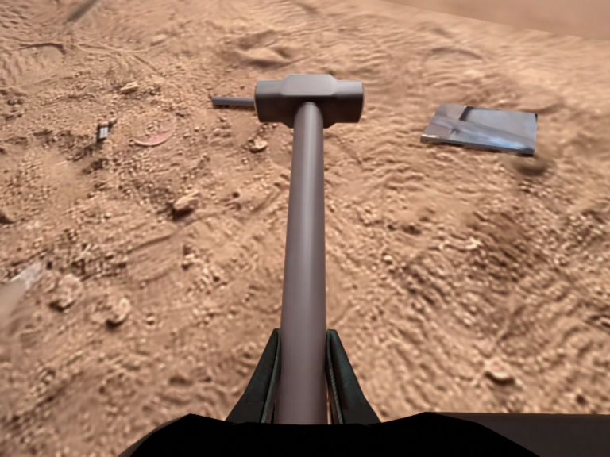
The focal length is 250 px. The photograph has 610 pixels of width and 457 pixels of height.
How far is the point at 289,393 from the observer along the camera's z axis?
0.093 meters

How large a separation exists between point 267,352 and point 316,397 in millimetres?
24

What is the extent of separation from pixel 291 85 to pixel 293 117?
2.0cm

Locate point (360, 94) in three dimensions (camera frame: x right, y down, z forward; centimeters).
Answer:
(3.7, -8.9, 16.9)

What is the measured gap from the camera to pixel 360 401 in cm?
7.8

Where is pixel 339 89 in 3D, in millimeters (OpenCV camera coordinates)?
(23, -94, 171)

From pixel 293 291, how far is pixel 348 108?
131mm

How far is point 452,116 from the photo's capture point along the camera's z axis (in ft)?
1.082

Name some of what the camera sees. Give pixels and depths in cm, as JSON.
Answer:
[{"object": "grey metal rod", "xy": [249, 100], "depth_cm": 34.0}, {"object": "dark grey hammer", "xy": [301, 288], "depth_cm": 11.0}]

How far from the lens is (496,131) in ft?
1.046

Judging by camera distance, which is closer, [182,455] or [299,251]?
[182,455]

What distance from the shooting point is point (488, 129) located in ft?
1.050

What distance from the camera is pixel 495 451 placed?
13 millimetres

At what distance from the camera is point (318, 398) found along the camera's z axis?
0.093 metres

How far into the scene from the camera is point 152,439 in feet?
0.046

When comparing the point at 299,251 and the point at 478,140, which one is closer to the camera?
the point at 299,251

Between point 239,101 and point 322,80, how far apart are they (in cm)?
20.7

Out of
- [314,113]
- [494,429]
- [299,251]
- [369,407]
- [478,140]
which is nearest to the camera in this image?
[494,429]
